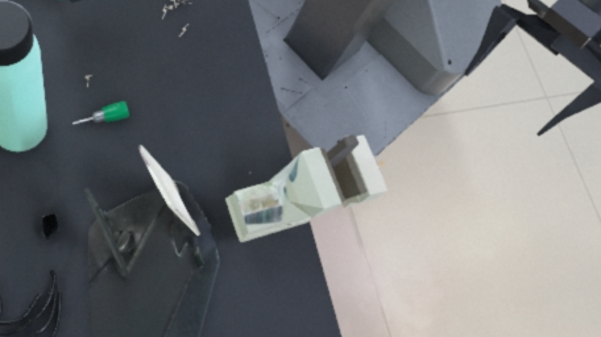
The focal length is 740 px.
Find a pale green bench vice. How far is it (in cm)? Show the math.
Location: (258, 215)
Opposite edges: (229, 213), (375, 161)
Apparent span = √((375 - 229)² + (213 - 161)²) = 155 px
Actual span ≈ 15.8 cm
Distance from the camera = focal length × actual span / apparent span = 740 × 15.8 / 155 = 75.4 cm
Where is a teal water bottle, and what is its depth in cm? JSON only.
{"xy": [16, 109], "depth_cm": 69.5}
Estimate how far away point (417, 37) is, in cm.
149.5
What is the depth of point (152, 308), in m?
0.75
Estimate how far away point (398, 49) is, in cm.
155.0
